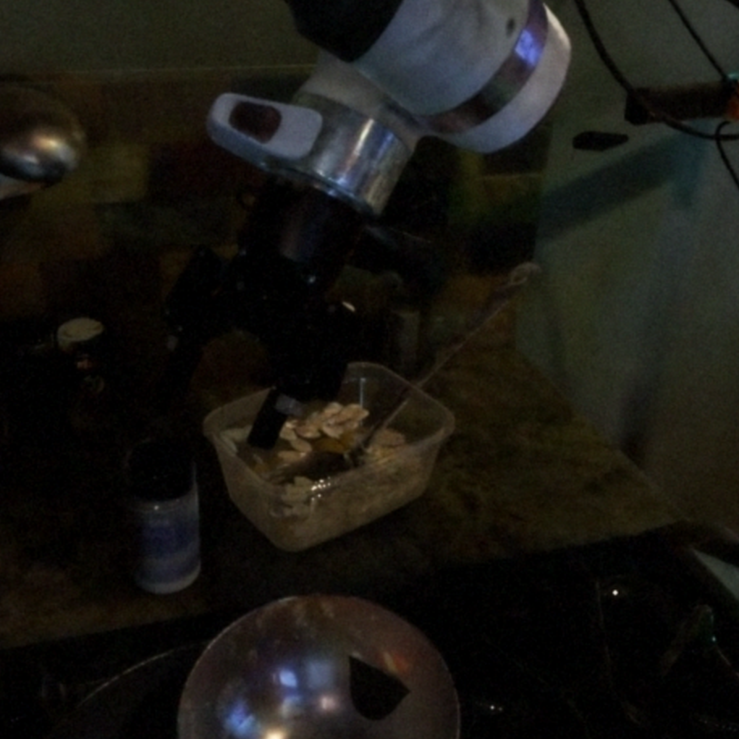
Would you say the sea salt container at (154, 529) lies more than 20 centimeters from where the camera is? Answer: Yes.
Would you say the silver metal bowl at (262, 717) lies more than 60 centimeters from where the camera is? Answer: No.
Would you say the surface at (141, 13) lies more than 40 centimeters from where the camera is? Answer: Yes.
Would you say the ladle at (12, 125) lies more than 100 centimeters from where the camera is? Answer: No.
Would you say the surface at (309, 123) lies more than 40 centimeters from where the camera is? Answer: Yes.
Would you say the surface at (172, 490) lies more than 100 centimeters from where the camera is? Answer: No.
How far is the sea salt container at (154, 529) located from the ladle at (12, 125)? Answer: 29.5 centimeters.
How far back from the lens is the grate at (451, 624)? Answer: 52.3 centimeters.
